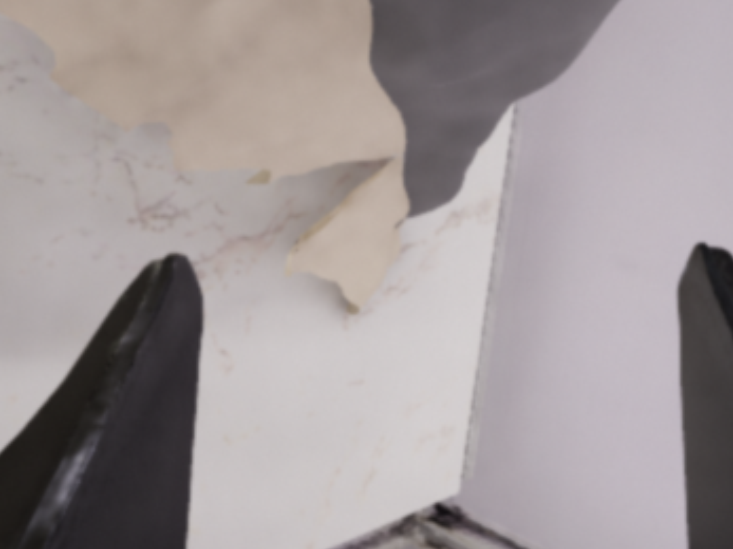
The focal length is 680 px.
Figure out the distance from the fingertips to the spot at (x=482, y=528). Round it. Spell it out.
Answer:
forty-two centimetres
